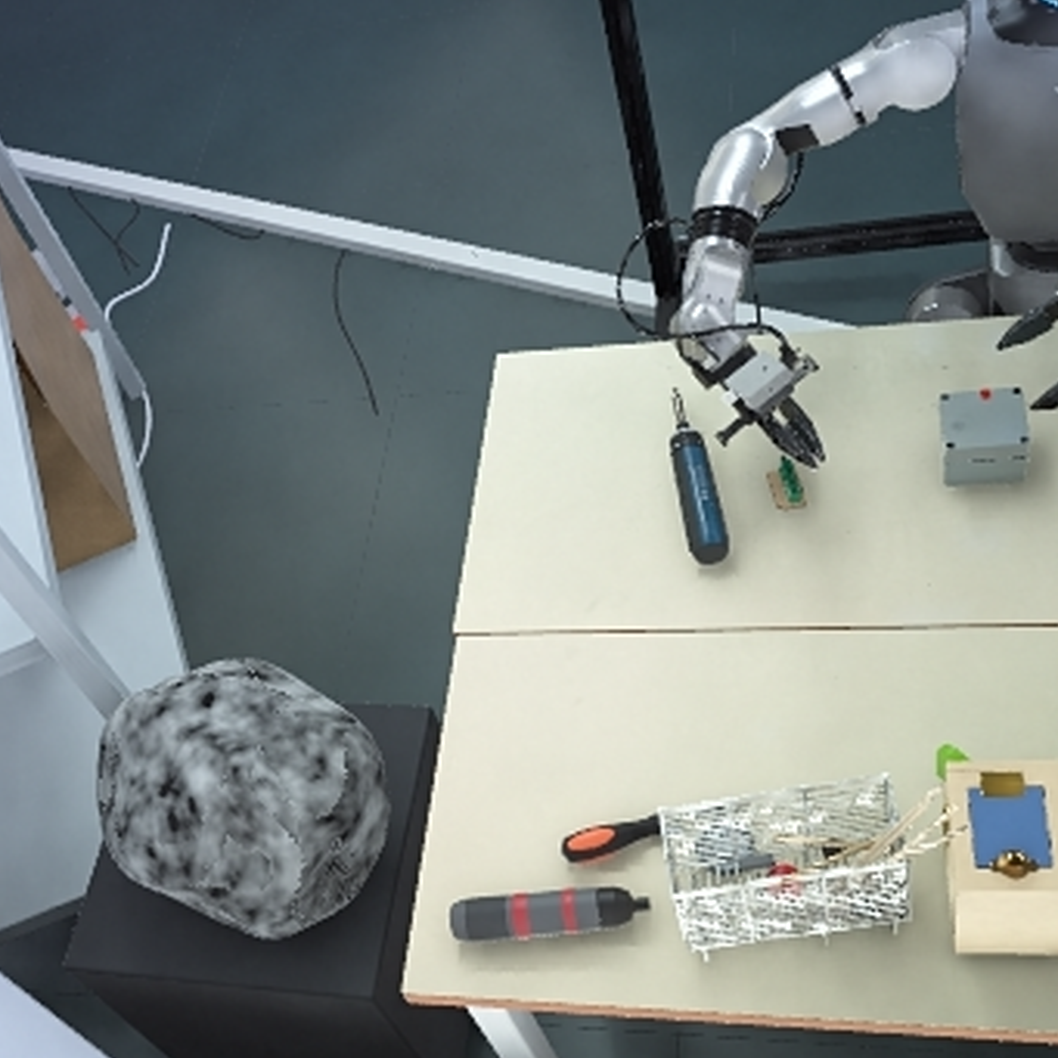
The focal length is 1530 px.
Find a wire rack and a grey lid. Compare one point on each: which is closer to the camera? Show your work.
Wire rack: at (888, 798), depth: about 126.2 cm
Grey lid: at (975, 432), depth: about 151.8 cm
Comparison: 126.2 < 151.8
Answer: wire rack
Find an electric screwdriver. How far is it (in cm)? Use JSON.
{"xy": [699, 485], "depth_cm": 159.9}
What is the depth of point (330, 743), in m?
1.76
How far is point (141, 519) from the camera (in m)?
2.66
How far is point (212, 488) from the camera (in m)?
2.93
